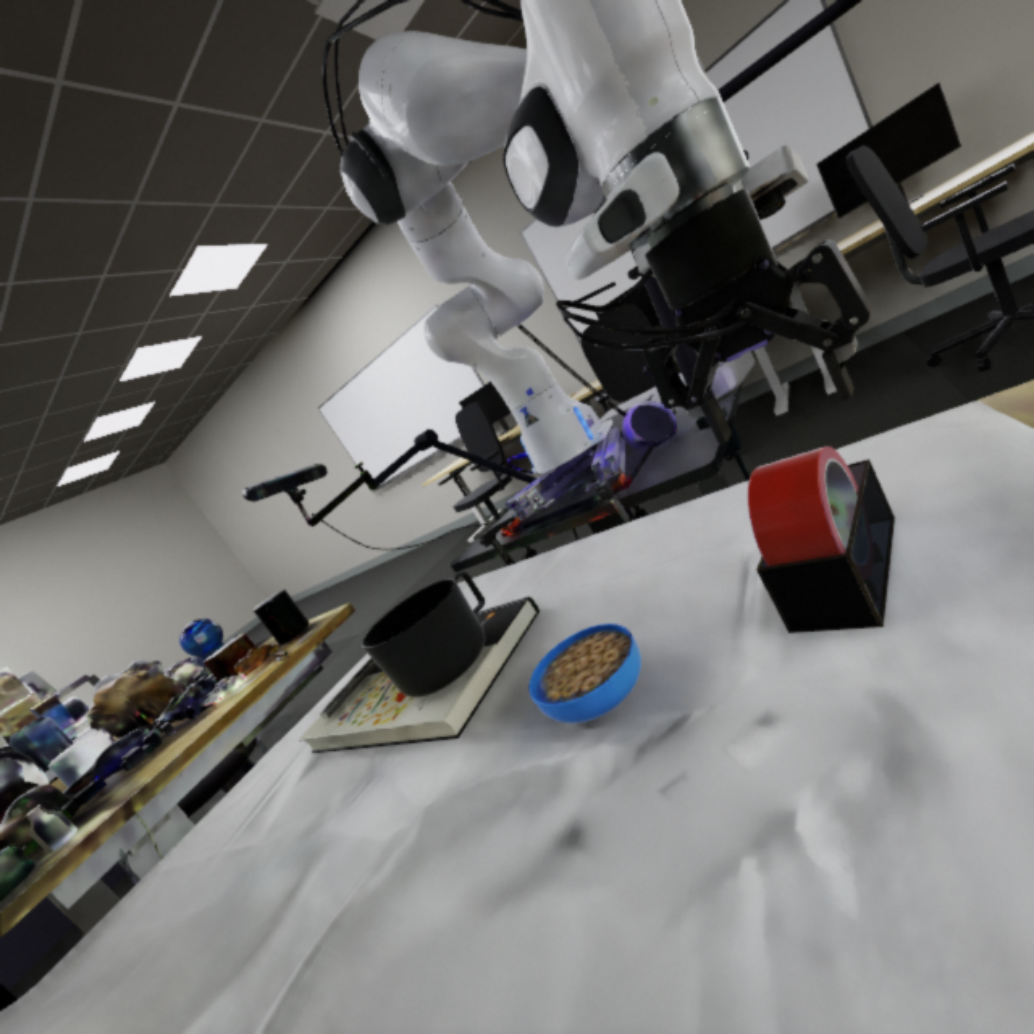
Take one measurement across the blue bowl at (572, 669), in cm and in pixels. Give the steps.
True size ≈ 9.4 cm
Edges: (539, 707), (636, 642)
Apparent size = sqrt((636 - 539)^2 + (707 - 642)^2) = 117 px
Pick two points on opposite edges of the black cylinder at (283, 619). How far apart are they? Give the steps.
True size ≈ 10.0 cm
Edges: (268, 599), (296, 636)
Apparent size = sqrt((296 - 268)^2 + (636 - 599)^2) = 46 px
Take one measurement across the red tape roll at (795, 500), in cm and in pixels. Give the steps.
True size ≈ 7.6 cm
Edges: (794, 455), (815, 558)
Apparent size = sqrt((815 - 794)^2 + (558 - 455)^2) = 105 px
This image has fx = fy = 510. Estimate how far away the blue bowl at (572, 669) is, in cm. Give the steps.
Depth = focal length * true size / apparent size = 510 * 9.4 / 117 = 41.0 cm
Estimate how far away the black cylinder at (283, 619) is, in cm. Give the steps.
Depth = focal length * true size / apparent size = 510 * 10.0 / 46 = 110.9 cm
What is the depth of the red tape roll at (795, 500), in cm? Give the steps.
Depth = focal length * true size / apparent size = 510 * 7.6 / 105 = 36.9 cm
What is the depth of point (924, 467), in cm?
47.5
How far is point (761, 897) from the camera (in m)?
0.235
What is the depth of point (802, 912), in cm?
22.2
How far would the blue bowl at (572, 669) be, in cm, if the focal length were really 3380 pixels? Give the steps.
Depth = focal length * true size / apparent size = 3380 * 9.4 / 117 = 271.6 cm
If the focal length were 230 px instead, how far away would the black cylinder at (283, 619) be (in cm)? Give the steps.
Depth = focal length * true size / apparent size = 230 * 10.0 / 46 = 50.0 cm
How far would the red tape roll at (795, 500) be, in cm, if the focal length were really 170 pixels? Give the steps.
Depth = focal length * true size / apparent size = 170 * 7.6 / 105 = 12.3 cm
